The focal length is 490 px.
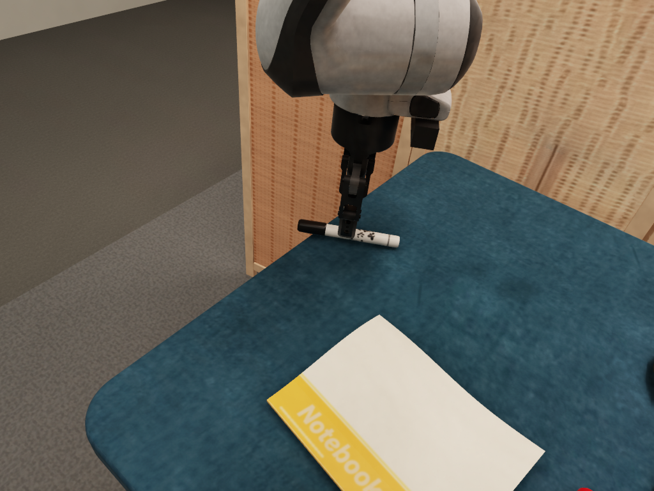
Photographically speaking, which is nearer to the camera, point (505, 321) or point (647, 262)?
point (505, 321)

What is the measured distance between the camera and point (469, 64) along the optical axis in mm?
400

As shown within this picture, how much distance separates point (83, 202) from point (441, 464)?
1.712m

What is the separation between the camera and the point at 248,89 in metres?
1.152

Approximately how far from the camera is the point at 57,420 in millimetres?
1192

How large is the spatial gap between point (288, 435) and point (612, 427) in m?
0.333

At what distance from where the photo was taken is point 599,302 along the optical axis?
63.3 cm

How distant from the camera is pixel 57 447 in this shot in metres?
1.146

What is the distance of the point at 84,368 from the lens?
1.301 metres

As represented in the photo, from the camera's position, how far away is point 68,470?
43.72 inches

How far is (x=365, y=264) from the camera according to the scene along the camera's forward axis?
0.648 metres

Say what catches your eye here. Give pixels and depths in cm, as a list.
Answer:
- notebook [443, 438]: 45.8 cm
- white marker [377, 239]: 66.7 cm

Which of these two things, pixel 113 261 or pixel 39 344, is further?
pixel 113 261

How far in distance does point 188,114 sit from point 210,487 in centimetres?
214.0

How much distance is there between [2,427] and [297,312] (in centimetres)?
101.1

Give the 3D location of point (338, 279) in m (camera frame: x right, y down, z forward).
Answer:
(0.015, 0.044, 0.624)

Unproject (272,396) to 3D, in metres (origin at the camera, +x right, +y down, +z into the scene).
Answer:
(-0.055, 0.151, 0.490)

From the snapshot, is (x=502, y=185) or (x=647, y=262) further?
(x=502, y=185)
